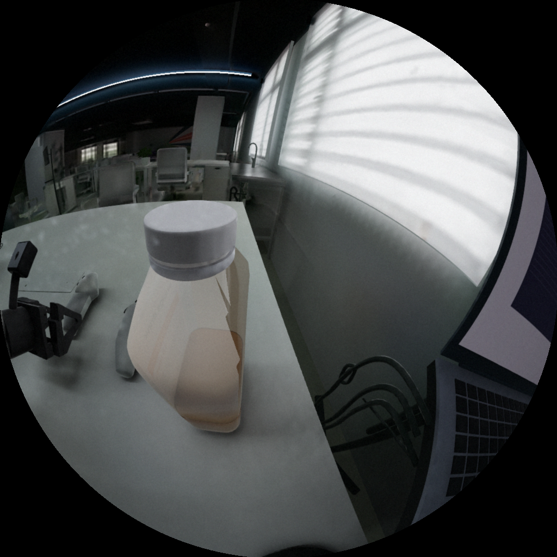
the depth at the handheld controller seen at column 78, row 301 (cm)?

around 20.2 cm

the depth at the spot at column 177, row 257 (cm)?

around 6.1 cm

the depth at the spot at column 178, row 215 (cm)?

around 6.8 cm

the depth at the spot at column 224, row 213 (cm)?

around 7.5 cm

the depth at the spot at column 289, row 398 (cm)?

around 21.4 cm

the depth at the spot at column 190, row 258 (cm)?

around 6.3 cm

depth from camera for the spot at column 139, row 280
[cm]

around 32.3 cm

Depth estimate for the spot at column 81, row 294, please. [cm]

around 21.2 cm

